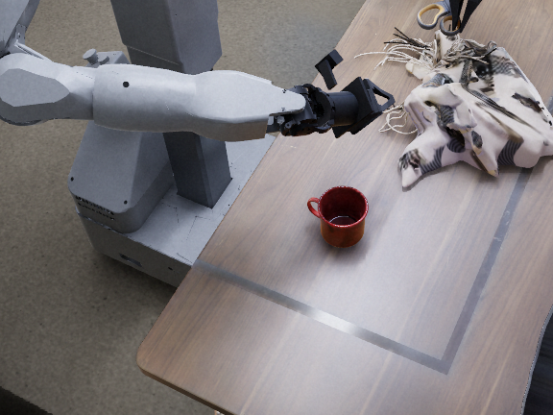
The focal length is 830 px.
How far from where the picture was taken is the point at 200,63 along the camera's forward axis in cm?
191.8

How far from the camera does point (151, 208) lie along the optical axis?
2344 millimetres

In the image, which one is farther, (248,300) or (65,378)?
(65,378)

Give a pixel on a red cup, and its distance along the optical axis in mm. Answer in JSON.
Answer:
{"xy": [348, 207], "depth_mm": 1544}

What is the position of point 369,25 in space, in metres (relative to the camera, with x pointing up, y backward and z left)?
(0.405, -1.847, -0.206)

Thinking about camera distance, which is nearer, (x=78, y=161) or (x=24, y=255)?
(x=78, y=161)

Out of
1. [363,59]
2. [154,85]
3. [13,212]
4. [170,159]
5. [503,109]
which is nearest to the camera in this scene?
[154,85]

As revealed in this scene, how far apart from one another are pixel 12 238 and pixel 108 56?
2.597 ft

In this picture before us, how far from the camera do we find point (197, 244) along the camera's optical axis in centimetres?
228.7

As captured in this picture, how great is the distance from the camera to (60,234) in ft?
8.603

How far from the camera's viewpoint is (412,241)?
1523mm

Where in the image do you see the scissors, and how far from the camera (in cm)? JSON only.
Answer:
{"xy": [445, 6], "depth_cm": 160.2}

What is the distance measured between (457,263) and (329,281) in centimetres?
23.1

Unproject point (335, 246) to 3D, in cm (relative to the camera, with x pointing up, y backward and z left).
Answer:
(-7.1, -151.9, -10.8)

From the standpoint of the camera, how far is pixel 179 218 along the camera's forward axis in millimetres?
2339

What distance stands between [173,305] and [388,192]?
462mm

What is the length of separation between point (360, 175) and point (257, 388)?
47.6 cm

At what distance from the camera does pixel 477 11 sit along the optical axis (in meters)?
1.853

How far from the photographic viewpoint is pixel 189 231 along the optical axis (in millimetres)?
2314
